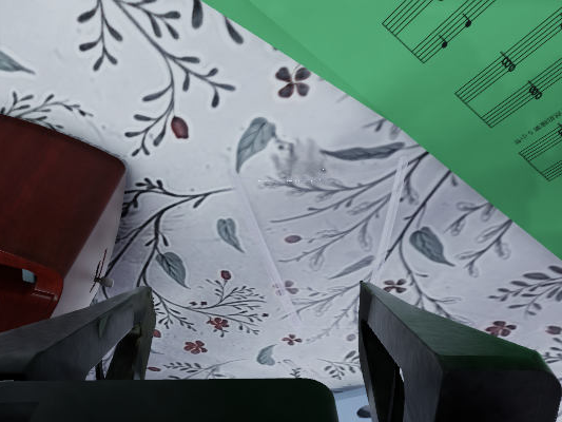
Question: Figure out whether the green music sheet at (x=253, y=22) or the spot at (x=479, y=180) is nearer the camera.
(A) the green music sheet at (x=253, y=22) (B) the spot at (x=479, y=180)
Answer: A

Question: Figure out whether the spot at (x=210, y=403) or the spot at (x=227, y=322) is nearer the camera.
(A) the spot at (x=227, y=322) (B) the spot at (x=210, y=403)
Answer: B

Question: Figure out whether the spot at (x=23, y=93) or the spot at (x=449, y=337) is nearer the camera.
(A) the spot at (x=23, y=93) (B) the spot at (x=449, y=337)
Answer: B

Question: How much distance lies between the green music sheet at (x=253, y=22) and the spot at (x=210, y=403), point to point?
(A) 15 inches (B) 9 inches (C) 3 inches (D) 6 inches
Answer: D

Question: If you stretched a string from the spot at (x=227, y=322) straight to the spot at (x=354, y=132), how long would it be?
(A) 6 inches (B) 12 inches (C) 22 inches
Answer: A

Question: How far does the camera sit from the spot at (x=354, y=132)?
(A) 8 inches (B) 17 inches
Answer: A

